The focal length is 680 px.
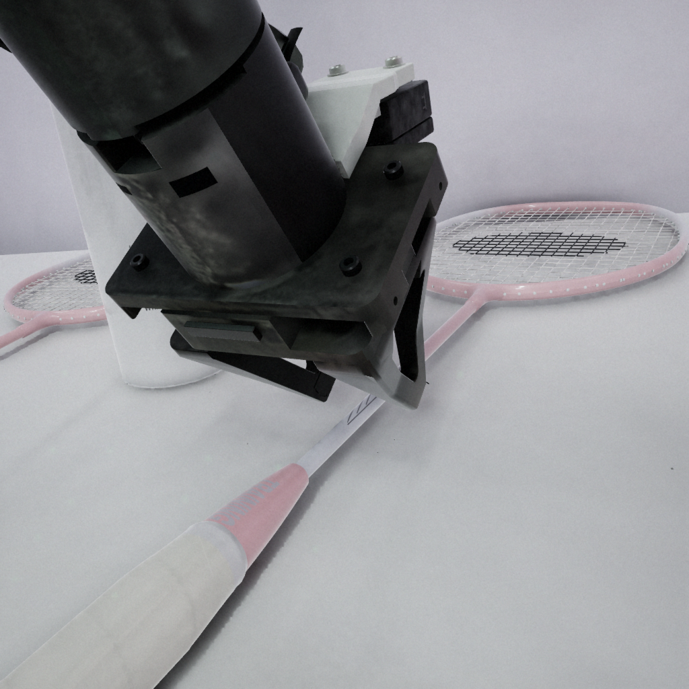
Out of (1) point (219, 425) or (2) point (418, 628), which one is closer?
(2) point (418, 628)

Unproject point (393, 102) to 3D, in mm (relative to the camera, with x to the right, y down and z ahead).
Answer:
(18, -89, 251)

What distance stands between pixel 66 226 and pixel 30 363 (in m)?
0.36

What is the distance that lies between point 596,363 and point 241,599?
0.669ft

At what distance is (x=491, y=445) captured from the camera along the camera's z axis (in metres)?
0.27

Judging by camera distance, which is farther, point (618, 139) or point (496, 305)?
point (618, 139)

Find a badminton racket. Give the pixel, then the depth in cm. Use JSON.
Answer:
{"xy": [179, 603], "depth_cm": 17.8}

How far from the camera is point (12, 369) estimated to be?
0.41m

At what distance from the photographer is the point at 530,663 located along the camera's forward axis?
0.17 meters

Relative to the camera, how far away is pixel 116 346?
0.36 meters

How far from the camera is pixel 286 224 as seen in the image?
0.19 metres

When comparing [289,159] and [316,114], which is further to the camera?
[316,114]

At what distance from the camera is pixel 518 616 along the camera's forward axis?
0.19 metres

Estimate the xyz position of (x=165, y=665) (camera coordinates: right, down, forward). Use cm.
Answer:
(-4.5, 8.0, 17.2)

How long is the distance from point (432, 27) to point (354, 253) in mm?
467

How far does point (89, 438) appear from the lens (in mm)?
317

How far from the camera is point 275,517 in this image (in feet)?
0.72

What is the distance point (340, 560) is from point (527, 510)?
0.214 feet
